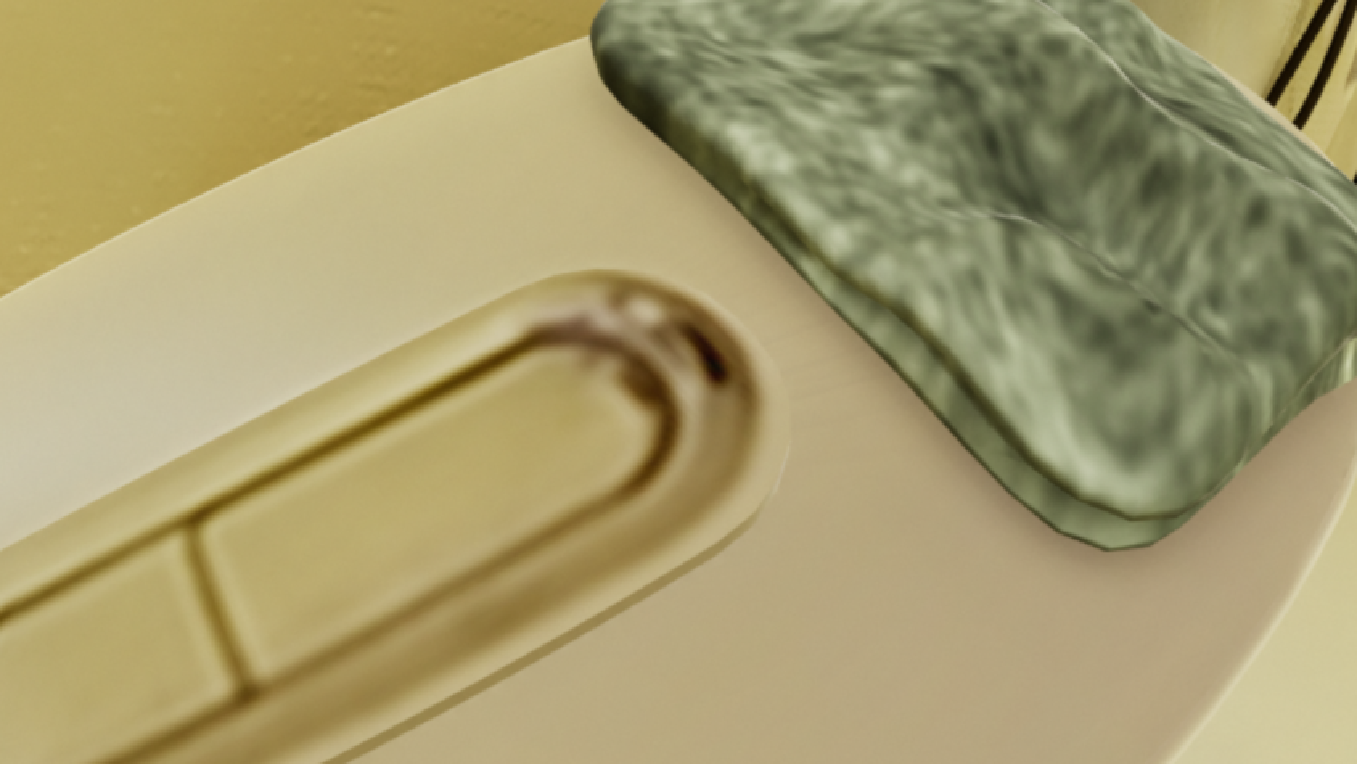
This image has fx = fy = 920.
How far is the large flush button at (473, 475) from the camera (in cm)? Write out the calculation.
Physical span ≈ 5.6 cm
Opposite edges: (218, 607), (657, 380)
Span in the image = √((657 - 218)² + (607 - 380)²) = 494 px
Distance from the camera = focal length × physical span / span in the image = 920 × 5.6 / 494 = 10.4 cm
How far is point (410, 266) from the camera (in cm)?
12.8
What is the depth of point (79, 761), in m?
0.080
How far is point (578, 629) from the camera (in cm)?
8.9
